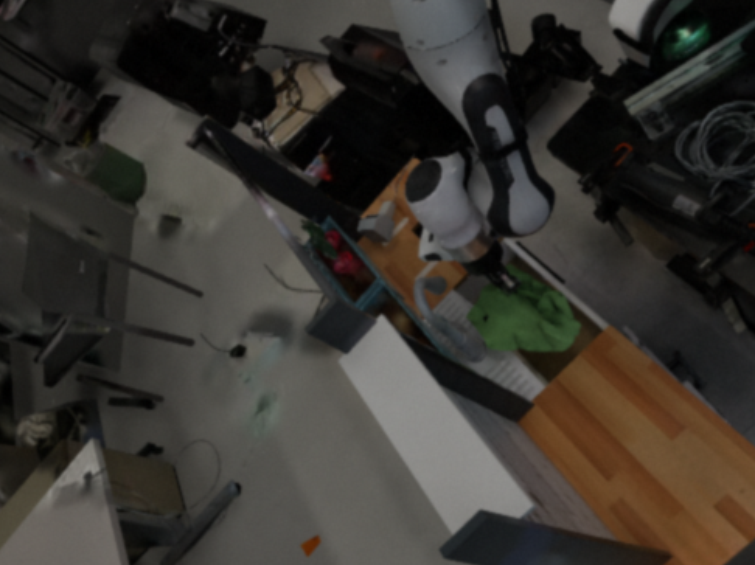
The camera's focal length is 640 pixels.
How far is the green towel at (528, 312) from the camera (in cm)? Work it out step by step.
True size ≈ 14.1 cm
Edges: (508, 350), (544, 284)
Size in pixels = √((544 - 508)² + (350 - 284)²) = 75 px
Depth = focal length · true size / size in pixels = 640 · 14.1 / 75 = 120.3 cm
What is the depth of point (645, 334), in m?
1.71
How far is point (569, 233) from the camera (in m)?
1.96
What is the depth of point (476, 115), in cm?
79.9
